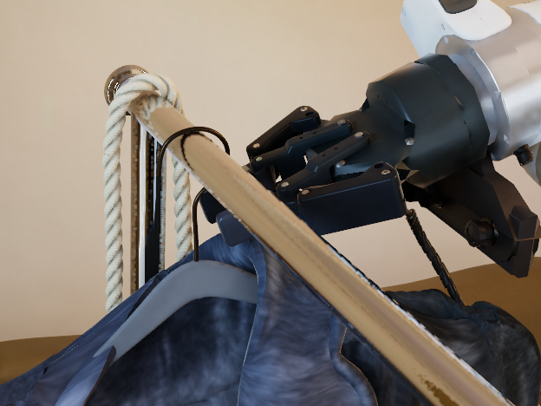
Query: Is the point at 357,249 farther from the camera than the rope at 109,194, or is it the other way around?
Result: the point at 357,249
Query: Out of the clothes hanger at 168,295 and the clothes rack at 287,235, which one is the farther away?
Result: the clothes hanger
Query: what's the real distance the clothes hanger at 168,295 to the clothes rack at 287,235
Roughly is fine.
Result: 7 in
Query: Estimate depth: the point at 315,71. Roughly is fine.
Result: 88 in
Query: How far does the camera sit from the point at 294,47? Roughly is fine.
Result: 87 in
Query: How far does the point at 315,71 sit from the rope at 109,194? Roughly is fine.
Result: 63 in
